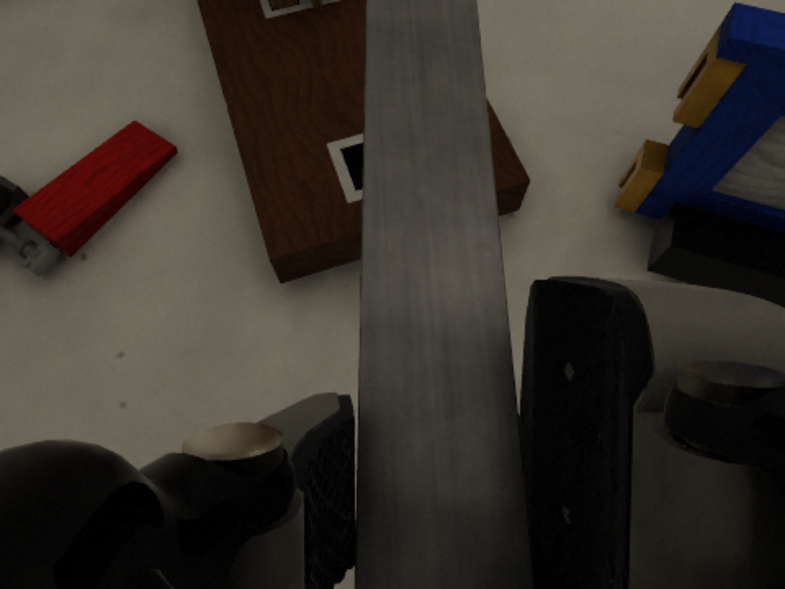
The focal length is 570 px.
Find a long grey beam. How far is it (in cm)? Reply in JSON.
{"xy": [422, 136], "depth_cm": 10.8}
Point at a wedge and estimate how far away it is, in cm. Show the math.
Position in the image: (67, 210)
Edges: (40, 235), (148, 129)
Size in pixels = √((148 - 40)² + (235 - 129)²) = 151 px
Actual size ≈ 6.9 cm
Depth = focal length × actual size / size in pixels = 570 × 6.9 / 151 = 26.0 cm
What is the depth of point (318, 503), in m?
0.067
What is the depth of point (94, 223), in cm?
25.1
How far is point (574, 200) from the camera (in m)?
0.261
